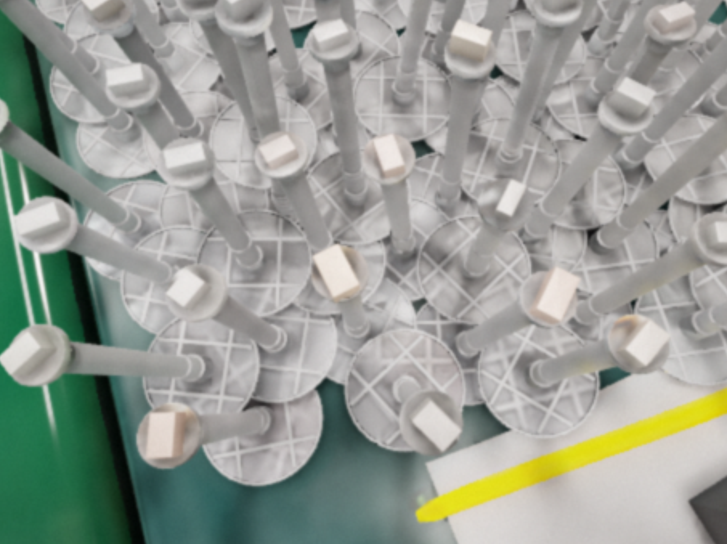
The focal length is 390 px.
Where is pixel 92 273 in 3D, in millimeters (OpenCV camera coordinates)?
(-230, 7, 348)

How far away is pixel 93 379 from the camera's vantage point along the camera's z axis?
0.31 metres

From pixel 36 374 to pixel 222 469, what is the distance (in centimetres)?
15.8

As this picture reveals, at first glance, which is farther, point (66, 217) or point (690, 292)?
point (690, 292)

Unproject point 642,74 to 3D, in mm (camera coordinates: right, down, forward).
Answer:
(177, -120, 249)

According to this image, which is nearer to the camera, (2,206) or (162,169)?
(162,169)

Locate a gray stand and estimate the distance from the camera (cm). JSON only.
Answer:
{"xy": [426, 384], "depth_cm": 29.8}

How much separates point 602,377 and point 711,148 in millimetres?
178

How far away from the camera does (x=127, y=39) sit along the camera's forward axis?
26.5cm

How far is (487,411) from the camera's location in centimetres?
29.6

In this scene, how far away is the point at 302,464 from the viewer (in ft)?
0.94

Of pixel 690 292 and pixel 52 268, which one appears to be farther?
pixel 52 268

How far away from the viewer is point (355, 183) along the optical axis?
32.4cm

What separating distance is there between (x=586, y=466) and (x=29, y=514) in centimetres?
40.7

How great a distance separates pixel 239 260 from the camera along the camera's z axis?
1.016 ft

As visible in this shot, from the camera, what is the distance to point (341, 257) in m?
0.18

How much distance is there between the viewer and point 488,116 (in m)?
0.38

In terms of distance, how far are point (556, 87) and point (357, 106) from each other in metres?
0.20
